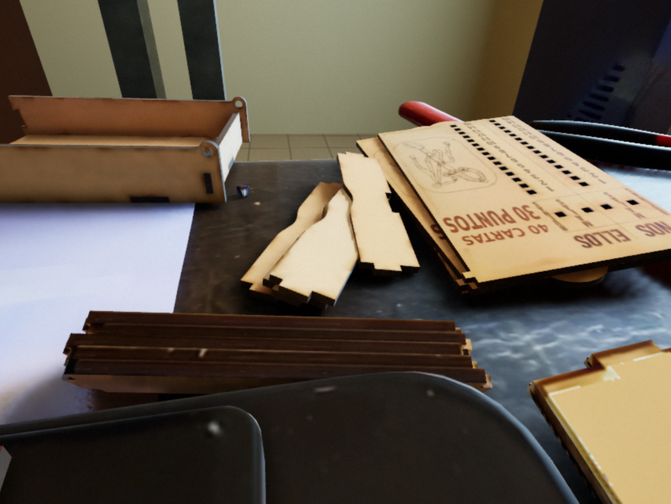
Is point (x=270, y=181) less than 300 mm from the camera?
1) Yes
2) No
1

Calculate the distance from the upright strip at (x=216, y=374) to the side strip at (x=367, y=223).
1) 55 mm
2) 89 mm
2

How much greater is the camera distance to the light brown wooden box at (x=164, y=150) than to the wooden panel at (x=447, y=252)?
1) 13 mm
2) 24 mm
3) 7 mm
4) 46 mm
2

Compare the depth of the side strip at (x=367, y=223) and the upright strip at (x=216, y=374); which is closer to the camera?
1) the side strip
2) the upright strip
2

